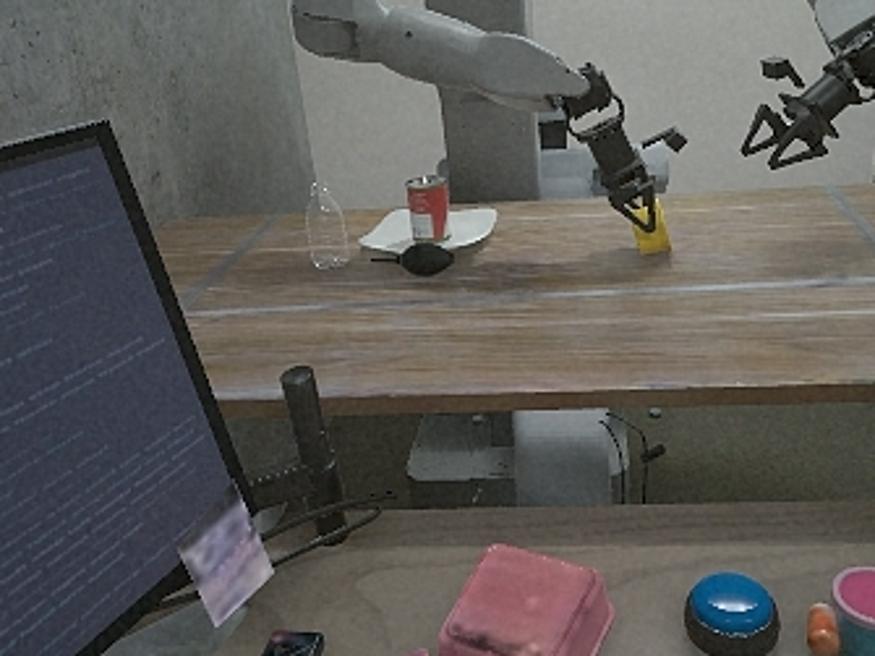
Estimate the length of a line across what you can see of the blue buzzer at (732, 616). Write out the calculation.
True size ≈ 8.2 cm
Endpoints: (684, 616), (778, 616)
Size in pixels = 778 - 684 = 94 px
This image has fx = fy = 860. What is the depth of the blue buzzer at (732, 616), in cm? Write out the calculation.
Distance = focal length · true size / size in pixels = 860 · 8.2 / 94 = 75.0 cm
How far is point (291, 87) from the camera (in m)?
2.43
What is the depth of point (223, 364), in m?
1.07
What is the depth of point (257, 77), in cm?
218.8
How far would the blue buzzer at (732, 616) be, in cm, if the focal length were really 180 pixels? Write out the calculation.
Distance = focal length · true size / size in pixels = 180 · 8.2 / 94 = 15.7 cm
